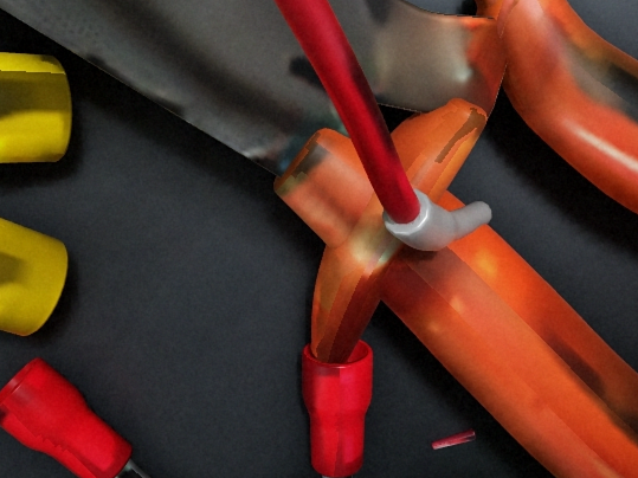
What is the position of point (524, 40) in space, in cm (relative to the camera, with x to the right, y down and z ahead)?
(2.5, -2.4, 9.5)

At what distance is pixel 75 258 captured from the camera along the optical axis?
12.0 centimetres

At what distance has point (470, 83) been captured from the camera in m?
0.098

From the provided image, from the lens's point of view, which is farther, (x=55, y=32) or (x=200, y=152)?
(x=200, y=152)

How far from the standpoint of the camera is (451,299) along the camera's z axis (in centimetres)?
9.8

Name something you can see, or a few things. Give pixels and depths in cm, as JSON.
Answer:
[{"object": "red pin terminal", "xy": [333, 411], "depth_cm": 11.4}]

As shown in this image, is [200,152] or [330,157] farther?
[200,152]

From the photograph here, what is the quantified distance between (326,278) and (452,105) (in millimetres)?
28

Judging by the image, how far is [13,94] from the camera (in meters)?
0.098

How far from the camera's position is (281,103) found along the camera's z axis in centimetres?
9.5

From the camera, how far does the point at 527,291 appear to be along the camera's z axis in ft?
0.328

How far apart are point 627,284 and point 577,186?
0.059 feet

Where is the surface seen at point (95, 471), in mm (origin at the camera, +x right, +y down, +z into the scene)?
(-33, 34, 118)

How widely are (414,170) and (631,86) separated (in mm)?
29

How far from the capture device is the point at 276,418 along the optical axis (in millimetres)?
125

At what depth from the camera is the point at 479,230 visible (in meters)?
0.100

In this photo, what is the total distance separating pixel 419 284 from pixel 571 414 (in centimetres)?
2.7
